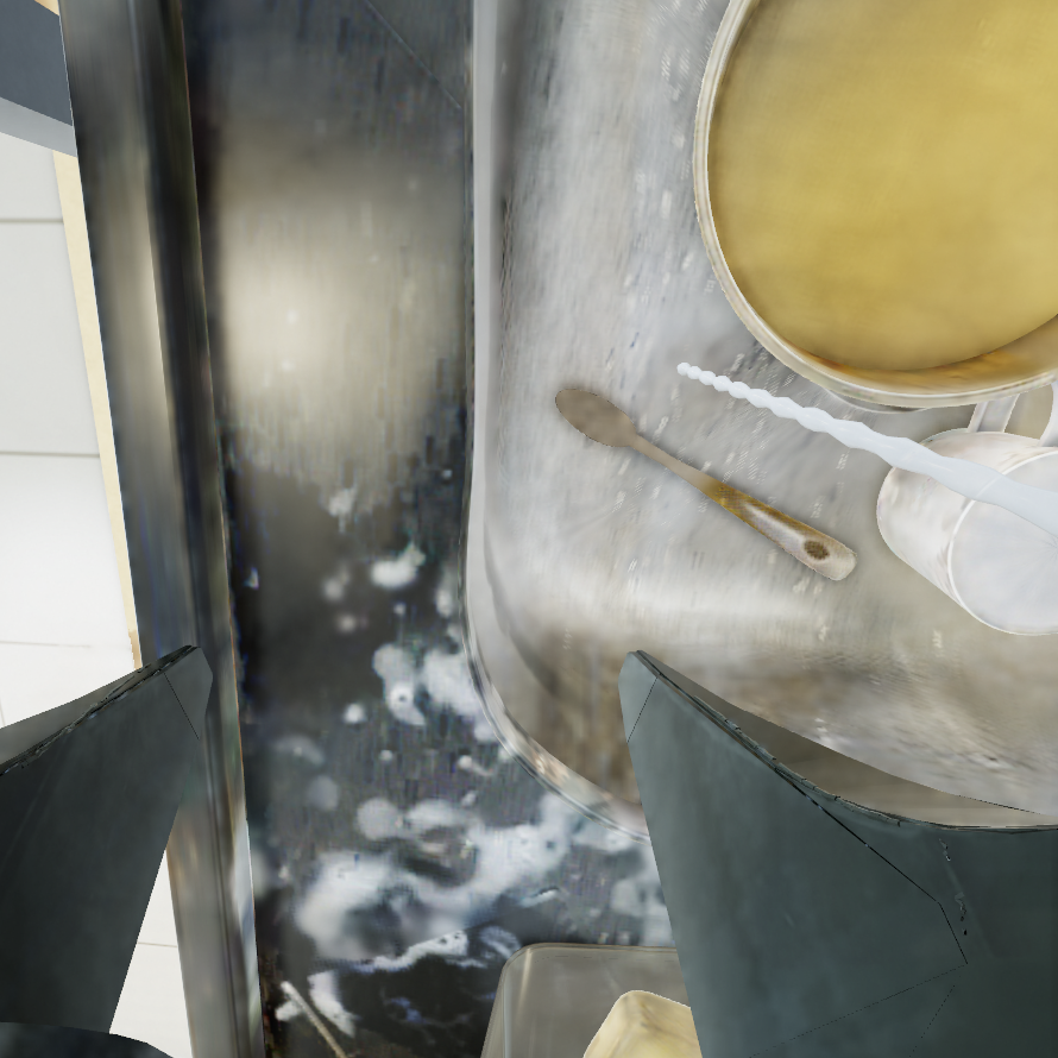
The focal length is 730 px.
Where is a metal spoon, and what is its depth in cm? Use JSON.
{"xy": [824, 550], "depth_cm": 39.4}
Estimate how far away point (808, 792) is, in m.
0.081
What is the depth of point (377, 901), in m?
0.283
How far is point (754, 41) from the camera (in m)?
0.278
